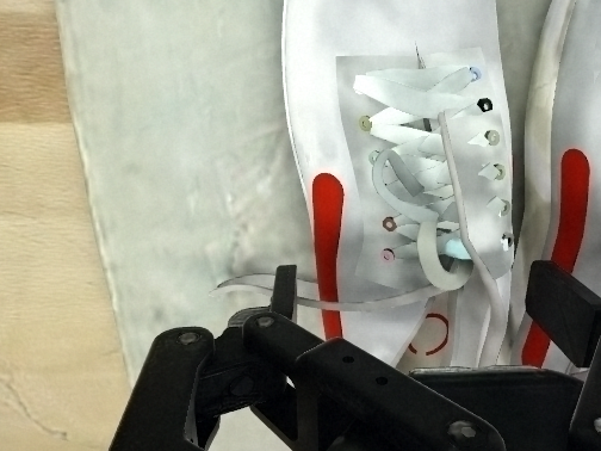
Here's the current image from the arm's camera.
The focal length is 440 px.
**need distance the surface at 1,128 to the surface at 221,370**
6.3 inches

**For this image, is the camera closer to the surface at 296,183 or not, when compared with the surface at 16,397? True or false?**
true

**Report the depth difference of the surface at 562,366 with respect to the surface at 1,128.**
-1.1 inches

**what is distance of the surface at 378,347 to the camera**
6.4 inches

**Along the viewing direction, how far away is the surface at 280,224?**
8.2 inches

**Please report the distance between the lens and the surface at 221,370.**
4.2 inches

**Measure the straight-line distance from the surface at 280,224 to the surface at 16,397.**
6.8 inches

